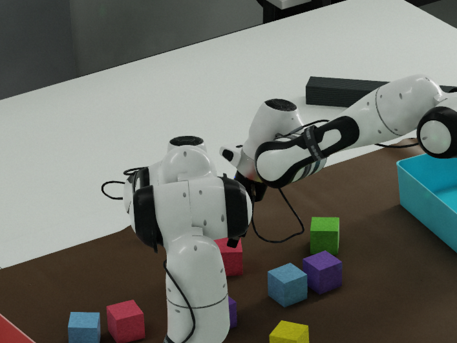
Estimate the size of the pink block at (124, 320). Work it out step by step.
Actual size ≈ 8.7 cm
Edges: (120, 302), (130, 341)
Size in the image = √((130 − 120)² + (341 − 302)²) = 40 px
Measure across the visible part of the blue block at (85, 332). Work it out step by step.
Actual size ≈ 7.0 cm
Edges: (67, 332), (100, 332)
Size in the image = 100 − 67 = 33 px
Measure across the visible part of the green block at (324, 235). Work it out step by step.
Actual size ≈ 6.4 cm
Edges: (310, 235), (339, 236)
Size in the image = √((339 − 310)² + (236 − 235)²) = 29 px
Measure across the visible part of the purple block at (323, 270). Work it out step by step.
Actual size ≈ 8.6 cm
Edges: (317, 253), (330, 290)
Size in the image = √((330 − 317)² + (290 − 253)²) = 39 px
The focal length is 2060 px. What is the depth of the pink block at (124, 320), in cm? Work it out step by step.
Distance from the camera = focal length × actual size / size in the image = 2060 × 8.7 / 40 = 448.1 cm
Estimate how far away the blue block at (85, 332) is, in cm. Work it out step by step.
Distance from the camera = focal length × actual size / size in the image = 2060 × 7.0 / 33 = 437.0 cm
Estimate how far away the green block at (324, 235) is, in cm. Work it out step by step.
Distance from the camera = focal length × actual size / size in the image = 2060 × 6.4 / 29 = 454.6 cm
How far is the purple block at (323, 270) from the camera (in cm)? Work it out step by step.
Distance from the camera = focal length × actual size / size in the image = 2060 × 8.6 / 39 = 454.3 cm
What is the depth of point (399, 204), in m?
4.80
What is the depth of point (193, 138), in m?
4.14
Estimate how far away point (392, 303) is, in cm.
443.6
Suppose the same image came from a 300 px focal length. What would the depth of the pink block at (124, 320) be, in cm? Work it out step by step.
Distance from the camera = focal length × actual size / size in the image = 300 × 8.7 / 40 = 65.2 cm
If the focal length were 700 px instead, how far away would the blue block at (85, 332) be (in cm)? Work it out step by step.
Distance from the camera = focal length × actual size / size in the image = 700 × 7.0 / 33 = 148.5 cm
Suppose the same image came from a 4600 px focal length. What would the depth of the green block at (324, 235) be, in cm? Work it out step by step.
Distance from the camera = focal length × actual size / size in the image = 4600 × 6.4 / 29 = 1015.2 cm
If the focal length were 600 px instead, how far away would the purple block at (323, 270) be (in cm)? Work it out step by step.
Distance from the camera = focal length × actual size / size in the image = 600 × 8.6 / 39 = 132.3 cm
